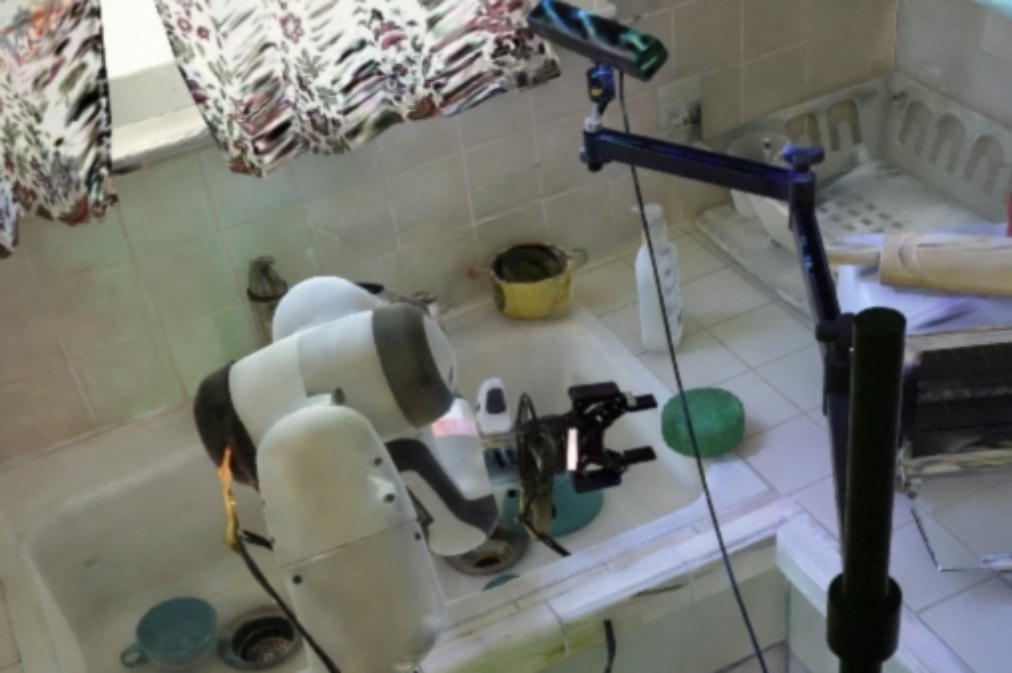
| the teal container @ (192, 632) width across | 0.11 metres |
